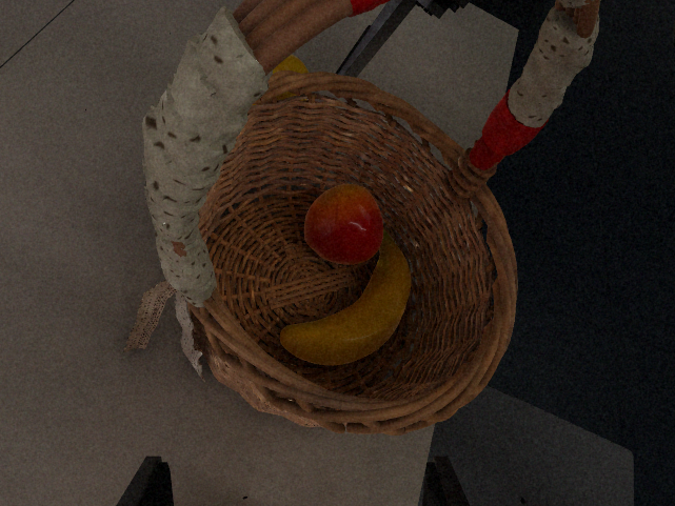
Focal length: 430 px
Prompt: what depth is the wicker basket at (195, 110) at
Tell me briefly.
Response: The camera is 0.095 meters from the wicker basket at (195, 110).

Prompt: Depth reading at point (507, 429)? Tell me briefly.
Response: The depth is 0.843 meters.

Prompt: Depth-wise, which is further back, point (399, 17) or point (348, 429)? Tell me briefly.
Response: I think point (399, 17).

